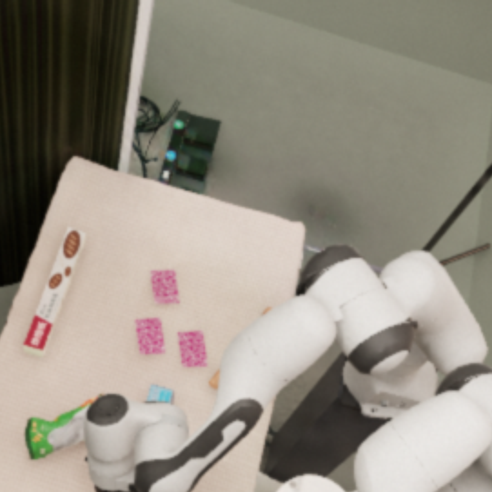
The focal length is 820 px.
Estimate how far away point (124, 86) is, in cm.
197.8
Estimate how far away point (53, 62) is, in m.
1.707
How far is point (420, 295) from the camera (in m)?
1.279
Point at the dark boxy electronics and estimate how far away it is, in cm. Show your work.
Position in the image: (182, 144)
Edges: (168, 146), (210, 157)
Size in the image = sqrt((210 - 168)**2 + (157 - 146)**2) = 43 px
Physical size ~ 15.7 cm
Depth = focal length * physical size / size in the image = 820 * 15.7 / 43 = 299.4 cm
